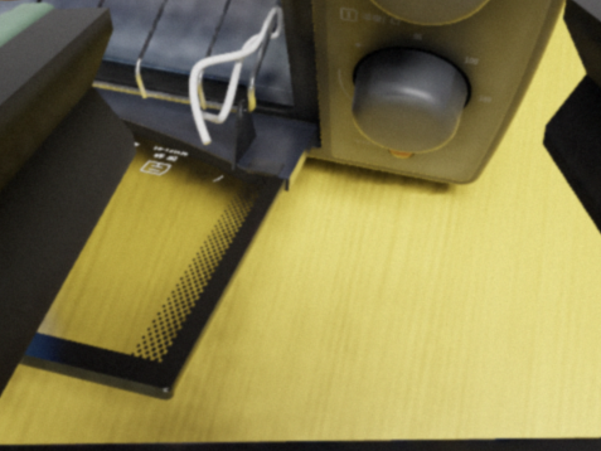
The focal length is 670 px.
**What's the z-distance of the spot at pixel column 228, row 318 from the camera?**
about 0.274 m

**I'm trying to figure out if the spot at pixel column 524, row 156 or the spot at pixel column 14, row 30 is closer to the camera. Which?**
the spot at pixel column 14, row 30

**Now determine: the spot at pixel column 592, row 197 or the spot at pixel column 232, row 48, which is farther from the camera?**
the spot at pixel column 232, row 48

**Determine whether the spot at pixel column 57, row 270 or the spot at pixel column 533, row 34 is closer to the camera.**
the spot at pixel column 57, row 270

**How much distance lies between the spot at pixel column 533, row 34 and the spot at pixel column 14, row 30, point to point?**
about 0.148 m

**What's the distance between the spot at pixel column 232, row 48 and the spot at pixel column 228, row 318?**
about 0.114 m

